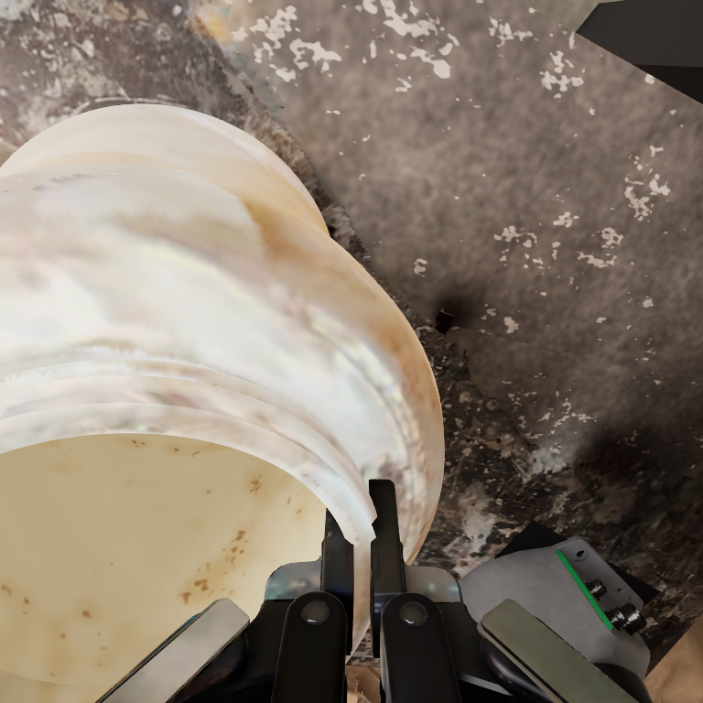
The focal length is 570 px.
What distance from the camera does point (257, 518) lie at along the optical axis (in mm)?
256

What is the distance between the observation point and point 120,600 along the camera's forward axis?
221 mm

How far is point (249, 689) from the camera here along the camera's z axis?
10.3 cm

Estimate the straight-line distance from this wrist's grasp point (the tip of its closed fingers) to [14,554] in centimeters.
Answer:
14.6

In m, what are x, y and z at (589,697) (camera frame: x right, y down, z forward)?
(0.039, 0.057, 0.093)

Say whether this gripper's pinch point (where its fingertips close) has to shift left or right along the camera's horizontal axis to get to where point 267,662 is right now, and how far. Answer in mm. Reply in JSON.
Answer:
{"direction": "left", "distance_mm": 18}

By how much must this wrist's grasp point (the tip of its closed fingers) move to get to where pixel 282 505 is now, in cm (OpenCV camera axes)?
(-3.4, 2.7, 10.0)

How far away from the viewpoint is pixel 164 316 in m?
0.12

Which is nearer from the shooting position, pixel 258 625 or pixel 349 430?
pixel 258 625

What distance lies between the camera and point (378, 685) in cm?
107.3

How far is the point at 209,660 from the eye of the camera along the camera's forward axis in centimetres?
10.0

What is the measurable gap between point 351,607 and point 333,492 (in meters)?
0.02

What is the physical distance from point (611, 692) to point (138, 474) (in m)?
0.24

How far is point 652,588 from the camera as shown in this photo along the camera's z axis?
0.57 metres

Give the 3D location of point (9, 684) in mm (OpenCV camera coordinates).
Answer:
(-89, 86, 147)

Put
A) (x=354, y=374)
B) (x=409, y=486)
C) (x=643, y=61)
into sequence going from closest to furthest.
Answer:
1. (x=354, y=374)
2. (x=409, y=486)
3. (x=643, y=61)

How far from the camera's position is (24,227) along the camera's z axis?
0.11 m

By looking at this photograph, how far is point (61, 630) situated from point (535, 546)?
0.41 m

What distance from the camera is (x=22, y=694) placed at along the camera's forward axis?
5.82 inches

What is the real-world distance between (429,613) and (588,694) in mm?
29

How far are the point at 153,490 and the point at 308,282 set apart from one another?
0.20 metres

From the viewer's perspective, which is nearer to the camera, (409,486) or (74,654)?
(409,486)

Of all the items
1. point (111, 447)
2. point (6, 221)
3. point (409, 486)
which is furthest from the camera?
point (111, 447)

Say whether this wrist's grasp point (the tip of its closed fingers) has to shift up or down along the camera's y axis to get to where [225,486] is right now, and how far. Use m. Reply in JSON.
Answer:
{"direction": "down", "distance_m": 0.025}

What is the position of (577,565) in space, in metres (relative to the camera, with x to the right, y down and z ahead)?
(0.207, 0.196, 0.521)

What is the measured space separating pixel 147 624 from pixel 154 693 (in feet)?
0.45

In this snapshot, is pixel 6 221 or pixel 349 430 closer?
pixel 6 221
